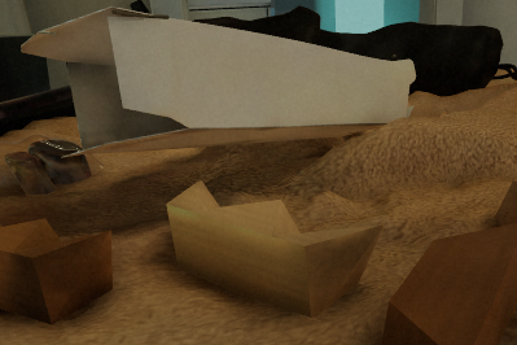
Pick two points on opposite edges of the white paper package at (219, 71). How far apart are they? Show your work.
True span ≈ 15.0 cm
Edges: (70, 83), (385, 59)
Span in the image = √((385 − 70)² + (83 − 59)²) = 316 px
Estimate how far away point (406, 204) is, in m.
0.186
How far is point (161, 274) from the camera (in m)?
0.158
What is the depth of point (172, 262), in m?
0.169
